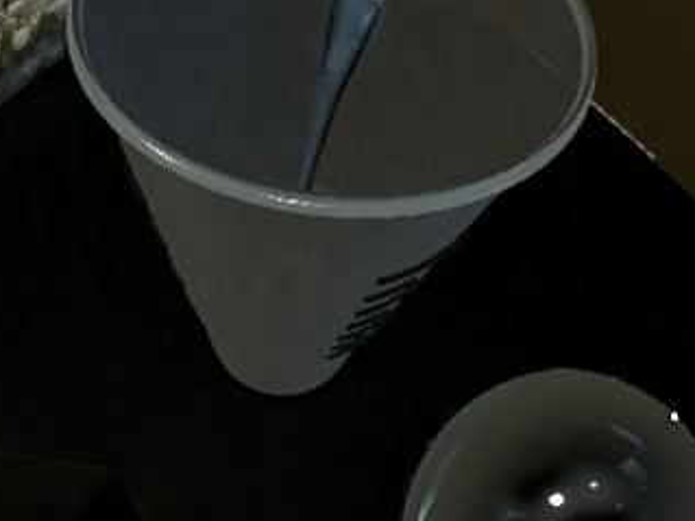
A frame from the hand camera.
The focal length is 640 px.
- How far from the camera would you say the tall plastic cup at (502, 27) is in cm? Reply in plain English.
- Roughly 14.1 centimetres from the viewpoint.
- What is the distance between the camera and point (343, 463) in cm? Reply in plain English.
- About 24.0 centimetres.
- distance from point (510, 190) to the tall plastic cup at (502, 27) in cm? Reply in plain English.
- Looks like 17.7 centimetres.
- What depth does the camera see point (510, 190) at in cm? Reply in plain English.
- 31.0 centimetres.
- what's the real distance point (343, 463) to point (645, 500)
(in cm) Reply in plain English.
- Estimated: 12.2 centimetres.
